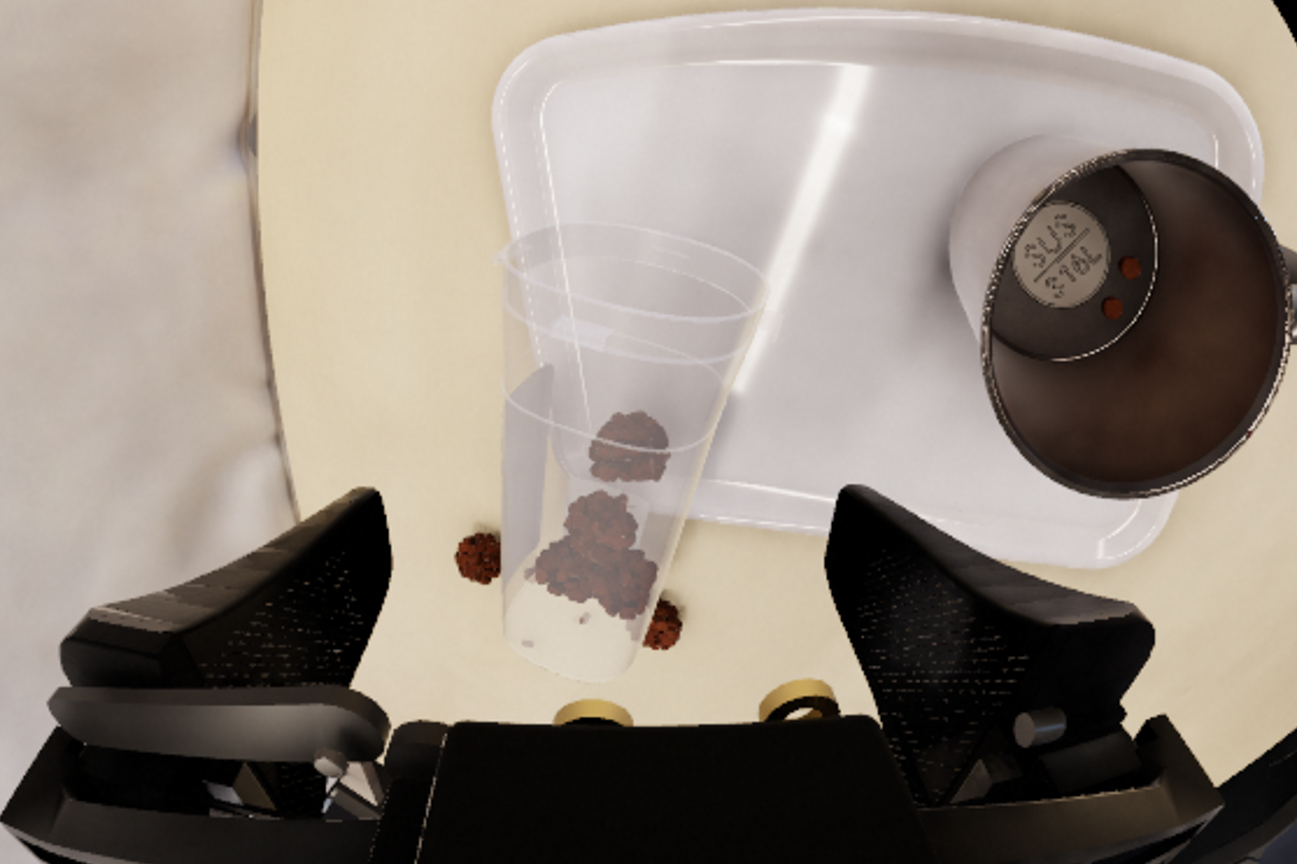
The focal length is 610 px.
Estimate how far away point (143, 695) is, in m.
0.048
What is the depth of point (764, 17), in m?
0.139
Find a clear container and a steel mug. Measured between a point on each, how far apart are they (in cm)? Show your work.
Clear container: at (578, 334), depth: about 14.2 cm
Steel mug: at (1128, 310), depth: about 14.7 cm
Difference across the image: about 18.0 cm
Depth difference = 14.7 - 14.2 = 0.5 cm
Straight-line distance = sqrt(difference across the image^2 + depth difference^2) = sqrt(18.0^2 + 0.5^2) = 18.0 cm
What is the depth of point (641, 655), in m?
0.351
